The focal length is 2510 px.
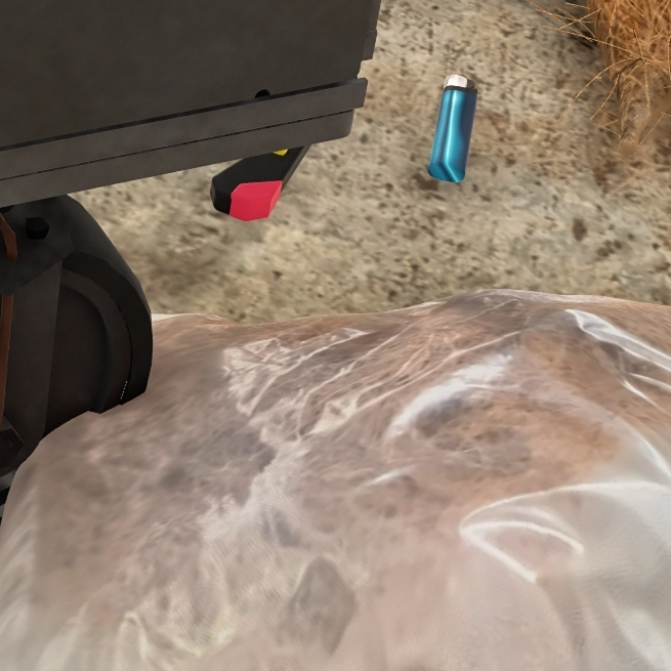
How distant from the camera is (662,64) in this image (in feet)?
4.110

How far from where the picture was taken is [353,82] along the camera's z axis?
783mm

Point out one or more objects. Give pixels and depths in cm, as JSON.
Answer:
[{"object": "blue lighter", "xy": [447, 142], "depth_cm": 120.6}]

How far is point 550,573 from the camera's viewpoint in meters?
0.804

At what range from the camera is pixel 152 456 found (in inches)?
35.11

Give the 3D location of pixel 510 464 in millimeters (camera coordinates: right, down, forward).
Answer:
(58, 43, 837)

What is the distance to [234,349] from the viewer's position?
0.942 m

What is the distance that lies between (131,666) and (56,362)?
0.479ft

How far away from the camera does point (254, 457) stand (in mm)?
869

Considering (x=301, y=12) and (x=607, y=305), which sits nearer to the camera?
(x=301, y=12)

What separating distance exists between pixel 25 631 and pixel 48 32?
0.222 metres

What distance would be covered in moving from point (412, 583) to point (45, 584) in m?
0.129

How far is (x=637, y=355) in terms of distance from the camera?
906 mm

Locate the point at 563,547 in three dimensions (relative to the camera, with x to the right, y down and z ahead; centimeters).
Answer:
(7.4, 6.9, 81.1)

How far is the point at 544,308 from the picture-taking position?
3.055ft

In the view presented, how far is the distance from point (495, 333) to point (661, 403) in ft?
0.221

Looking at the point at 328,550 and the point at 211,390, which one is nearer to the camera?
the point at 328,550

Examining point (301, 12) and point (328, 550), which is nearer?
point (301, 12)
